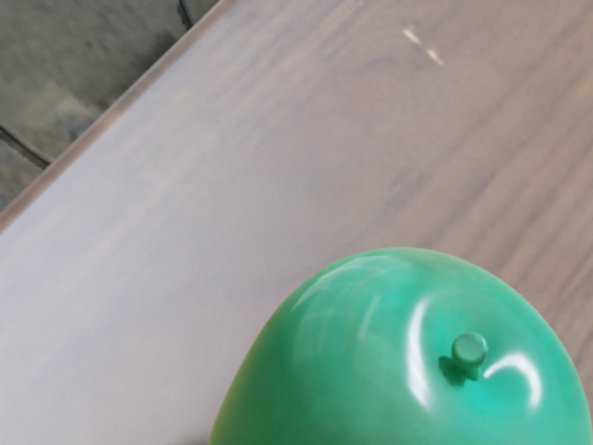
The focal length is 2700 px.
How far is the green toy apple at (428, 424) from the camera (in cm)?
52.1
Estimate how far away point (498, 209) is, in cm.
65.7
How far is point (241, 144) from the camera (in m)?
0.613
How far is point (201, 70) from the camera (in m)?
0.619
